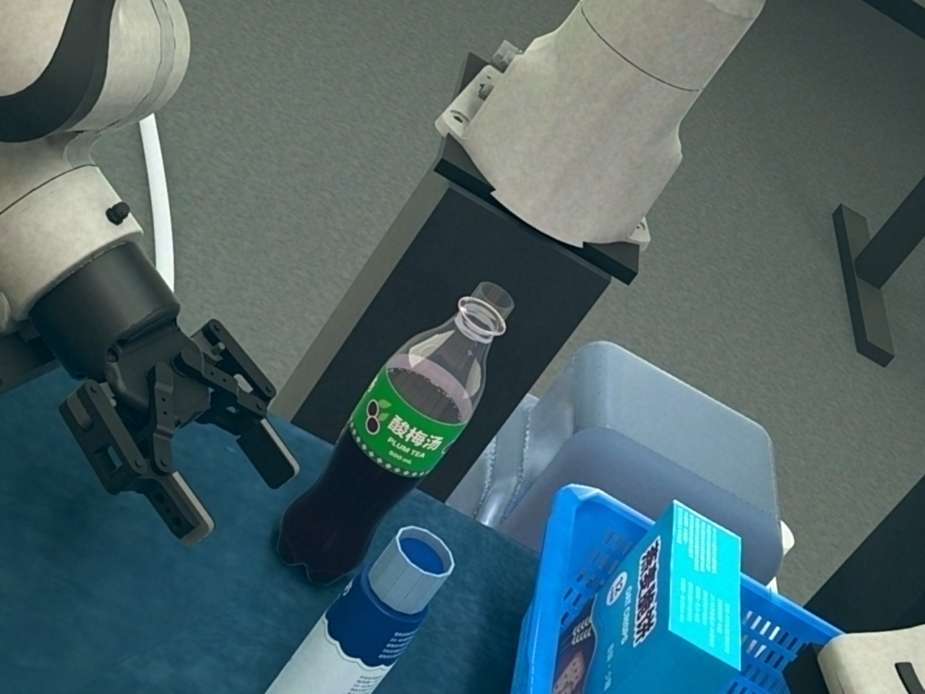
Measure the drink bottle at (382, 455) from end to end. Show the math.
Physical span ≈ 22.5 cm
Edges: (305, 566), (500, 287)
Span in pixels = sqrt((500 - 305)^2 + (566 - 287)^2) = 340 px
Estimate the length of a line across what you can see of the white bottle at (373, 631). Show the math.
Physical span ≈ 4.7 cm
Edges: (333, 601), (401, 652)
Span in pixels = sqrt((401 - 333)^2 + (652 - 601)^2) = 85 px
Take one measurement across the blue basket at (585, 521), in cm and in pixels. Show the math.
Physical span ≈ 12.4 cm
Edges: (516, 653), (612, 496)
Span in pixels = sqrt((612 - 516)^2 + (653 - 496)^2) = 184 px
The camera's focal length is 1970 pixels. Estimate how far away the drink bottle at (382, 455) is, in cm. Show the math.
Depth = focal length * physical span / span in pixels = 1970 * 22.5 / 340 = 130.4 cm
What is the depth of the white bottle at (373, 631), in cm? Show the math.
Depth = focal length * physical span / span in pixels = 1970 * 4.7 / 85 = 108.9 cm
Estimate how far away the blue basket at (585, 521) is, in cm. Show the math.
Depth = focal length * physical span / span in pixels = 1970 * 12.4 / 184 = 132.8 cm
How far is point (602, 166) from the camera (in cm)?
142.2
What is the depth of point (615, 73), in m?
1.39
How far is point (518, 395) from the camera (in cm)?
151.4
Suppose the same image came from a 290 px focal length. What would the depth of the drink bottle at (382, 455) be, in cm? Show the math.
Depth = focal length * physical span / span in pixels = 290 * 22.5 / 340 = 19.2 cm
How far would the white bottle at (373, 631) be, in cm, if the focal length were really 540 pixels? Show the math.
Depth = focal length * physical span / span in pixels = 540 * 4.7 / 85 = 29.9 cm
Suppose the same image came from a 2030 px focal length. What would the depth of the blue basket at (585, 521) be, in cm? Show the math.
Depth = focal length * physical span / span in pixels = 2030 * 12.4 / 184 = 136.8 cm
